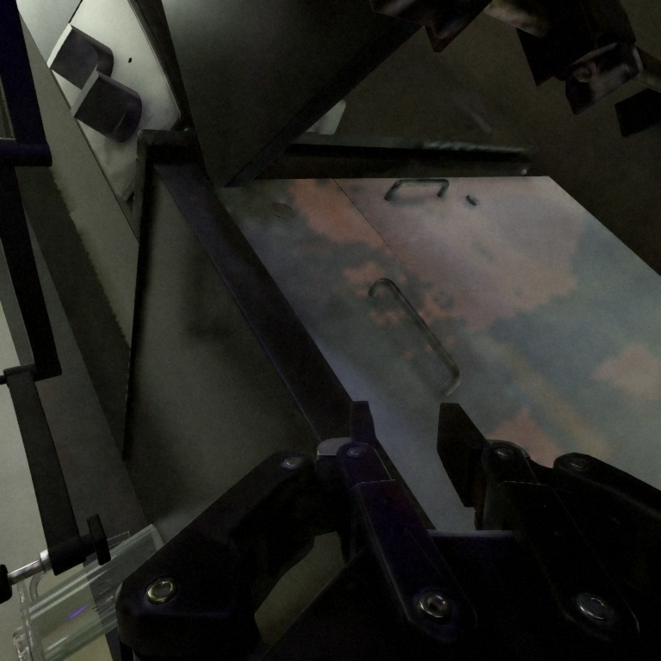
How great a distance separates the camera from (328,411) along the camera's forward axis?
252 mm

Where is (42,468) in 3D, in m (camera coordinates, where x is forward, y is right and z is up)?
(0.374, -0.254, -0.122)

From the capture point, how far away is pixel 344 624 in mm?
71

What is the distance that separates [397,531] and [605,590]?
36 mm

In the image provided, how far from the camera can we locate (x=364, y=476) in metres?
0.109

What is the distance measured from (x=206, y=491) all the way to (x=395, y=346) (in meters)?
0.243

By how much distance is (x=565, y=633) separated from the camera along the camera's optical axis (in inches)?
2.58

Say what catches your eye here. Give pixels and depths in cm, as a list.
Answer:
- lidded container (28, 637): 51.2 cm
- range knob (77, 51): 38.9 cm

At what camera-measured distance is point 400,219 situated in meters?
0.481

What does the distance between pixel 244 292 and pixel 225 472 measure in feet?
0.572

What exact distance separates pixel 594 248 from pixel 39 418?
2.536 feet

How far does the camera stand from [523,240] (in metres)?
0.578

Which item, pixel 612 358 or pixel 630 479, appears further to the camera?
pixel 612 358

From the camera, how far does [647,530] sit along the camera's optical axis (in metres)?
0.098

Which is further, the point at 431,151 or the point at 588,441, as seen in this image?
the point at 431,151

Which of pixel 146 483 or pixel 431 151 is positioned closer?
pixel 431 151

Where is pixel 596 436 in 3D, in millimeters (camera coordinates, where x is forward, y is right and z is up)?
(379, 239, -95)

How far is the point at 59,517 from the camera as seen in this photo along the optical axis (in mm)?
344
